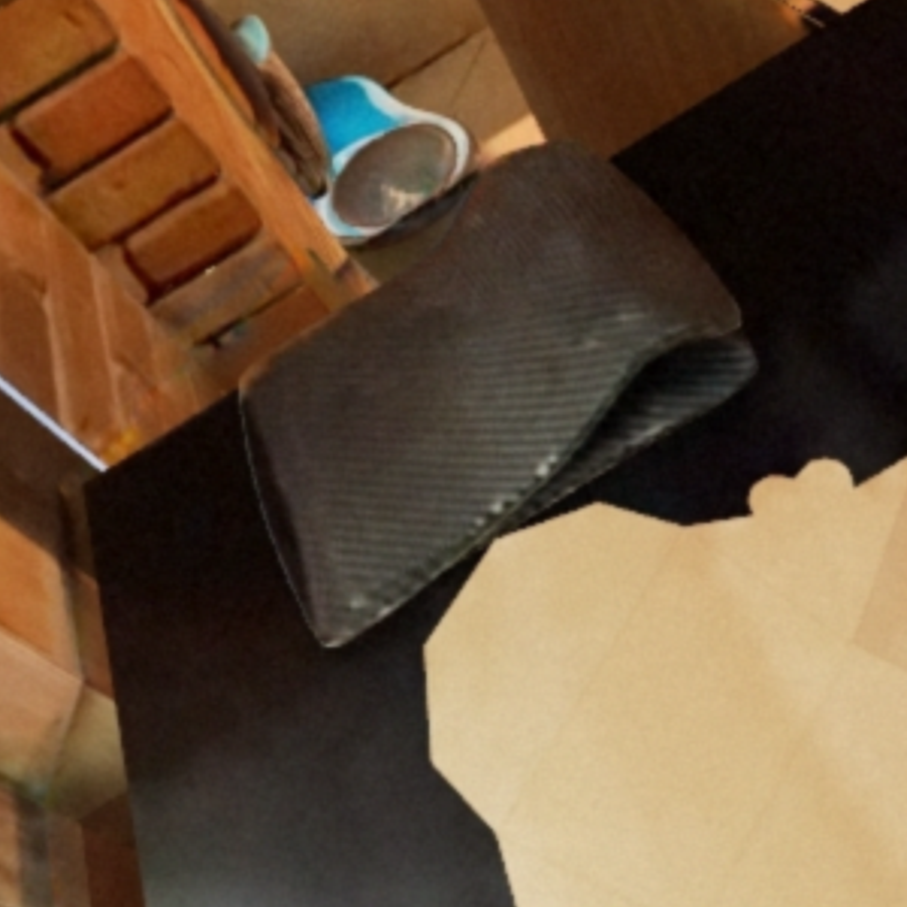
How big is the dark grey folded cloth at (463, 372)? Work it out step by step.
Actual span ≈ 23.2 cm
Opposite edges: (260, 503), (683, 232)
Apparent span = sqrt((683 - 260)^2 + (503 - 232)^2) = 502 px
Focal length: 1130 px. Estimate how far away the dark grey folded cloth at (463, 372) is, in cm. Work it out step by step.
Distance from the camera = focal length * actual span / apparent span = 1130 * 23.2 / 502 = 52.2 cm
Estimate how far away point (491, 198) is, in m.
0.59
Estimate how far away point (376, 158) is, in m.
1.95
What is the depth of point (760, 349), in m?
0.48
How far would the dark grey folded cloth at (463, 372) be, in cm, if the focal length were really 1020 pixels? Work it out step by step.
Distance from the camera = focal length * actual span / apparent span = 1020 * 23.2 / 502 = 47.1 cm
